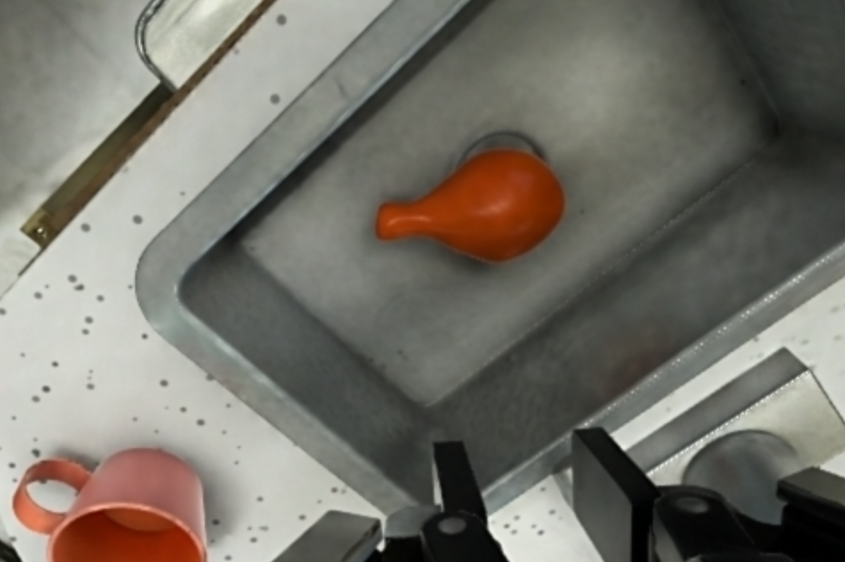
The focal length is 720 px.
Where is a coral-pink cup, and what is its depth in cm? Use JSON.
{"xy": [121, 557], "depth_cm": 30.0}
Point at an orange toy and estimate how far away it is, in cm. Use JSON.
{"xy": [500, 223], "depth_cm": 29.2}
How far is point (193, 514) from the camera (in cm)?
27.3
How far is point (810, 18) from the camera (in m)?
0.242
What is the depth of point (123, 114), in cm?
75.4
